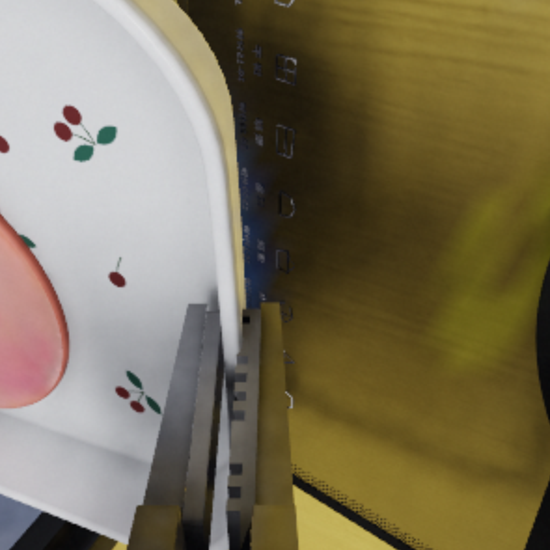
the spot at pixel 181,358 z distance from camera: 5 inches.
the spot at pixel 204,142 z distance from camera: 4 inches.
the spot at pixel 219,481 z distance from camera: 7 inches.
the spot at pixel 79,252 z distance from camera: 6 inches.
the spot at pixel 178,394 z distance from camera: 5 inches.
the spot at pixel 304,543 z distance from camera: 15 inches.
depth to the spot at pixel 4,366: 8 inches.
